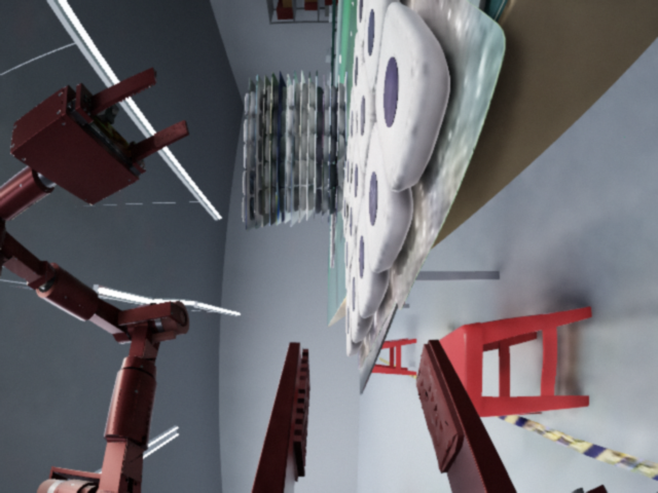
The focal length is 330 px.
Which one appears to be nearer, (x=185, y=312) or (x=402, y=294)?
(x=402, y=294)

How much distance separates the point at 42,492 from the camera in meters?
0.263

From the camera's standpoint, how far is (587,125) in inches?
30.31

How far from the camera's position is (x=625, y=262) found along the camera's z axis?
646 mm

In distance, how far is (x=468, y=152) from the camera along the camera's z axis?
0.051 metres

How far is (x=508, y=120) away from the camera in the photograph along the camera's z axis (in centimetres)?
6.4

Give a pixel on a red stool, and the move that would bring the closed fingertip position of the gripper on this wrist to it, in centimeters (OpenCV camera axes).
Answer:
[468, 338], offset (36.2, 20.3, 70.1)

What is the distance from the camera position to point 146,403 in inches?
16.95

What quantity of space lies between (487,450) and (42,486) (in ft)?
1.992

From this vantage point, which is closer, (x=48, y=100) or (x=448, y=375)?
(x=448, y=375)

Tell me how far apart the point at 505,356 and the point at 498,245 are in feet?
1.920

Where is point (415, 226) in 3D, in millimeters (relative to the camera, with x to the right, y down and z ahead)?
(23, -5, 86)

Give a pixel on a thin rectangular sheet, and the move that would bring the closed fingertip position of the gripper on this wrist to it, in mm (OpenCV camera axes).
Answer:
[282,196], offset (-83, -119, 374)

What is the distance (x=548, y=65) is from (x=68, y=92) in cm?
36.9

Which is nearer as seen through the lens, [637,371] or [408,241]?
[408,241]

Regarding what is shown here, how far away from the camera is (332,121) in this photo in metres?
0.464

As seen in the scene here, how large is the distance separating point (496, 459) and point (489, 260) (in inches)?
64.18

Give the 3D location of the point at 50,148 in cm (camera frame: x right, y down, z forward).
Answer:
(-28.5, -10.1, 24.7)

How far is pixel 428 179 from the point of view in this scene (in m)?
0.075
